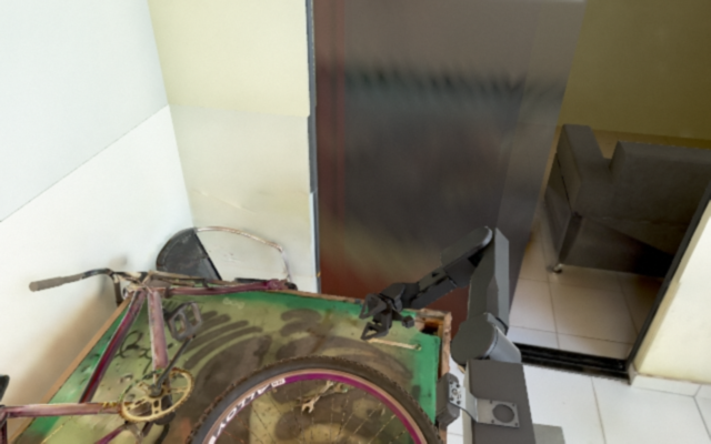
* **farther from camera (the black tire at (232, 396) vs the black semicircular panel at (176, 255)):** The black semicircular panel
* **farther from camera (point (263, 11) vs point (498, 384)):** Point (263, 11)
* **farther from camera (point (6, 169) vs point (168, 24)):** Point (168, 24)
